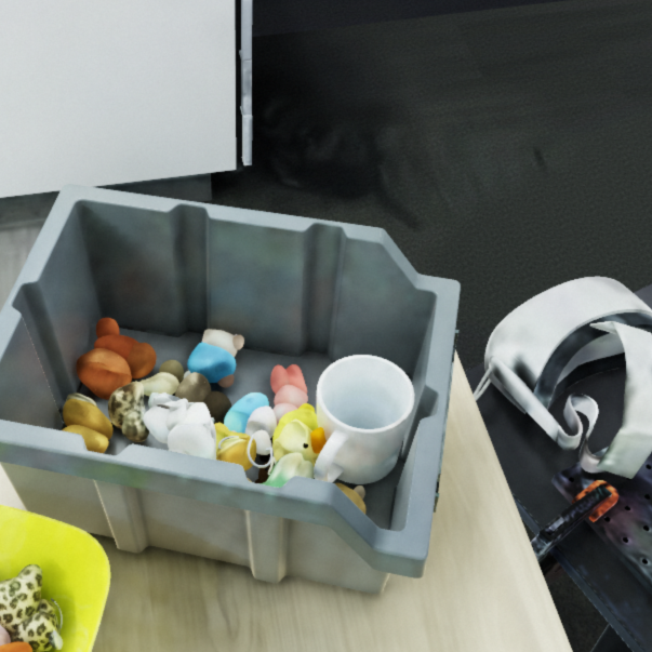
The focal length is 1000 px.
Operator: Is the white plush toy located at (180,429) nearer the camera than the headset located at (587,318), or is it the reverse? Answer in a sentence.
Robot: For the white plush toy located at (180,429) versus the headset located at (587,318), closer to the camera is the white plush toy.
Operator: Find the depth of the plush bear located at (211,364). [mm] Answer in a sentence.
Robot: Seen from the camera, the plush bear located at (211,364) lies at a depth of 903 mm.
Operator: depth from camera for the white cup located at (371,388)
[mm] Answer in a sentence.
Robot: In camera coordinates, the white cup located at (371,388) has a depth of 878 mm.
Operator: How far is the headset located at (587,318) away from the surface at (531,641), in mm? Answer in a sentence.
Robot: As the crow flies, the headset located at (587,318) to the surface at (531,641) is 377 mm.
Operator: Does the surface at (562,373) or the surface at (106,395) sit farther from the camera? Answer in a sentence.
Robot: Of the surface at (562,373) and the surface at (106,395), the more distant from the viewpoint is the surface at (562,373).
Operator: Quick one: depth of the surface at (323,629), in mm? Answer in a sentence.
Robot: The distance between the camera and the surface at (323,629) comes out to 799 mm.
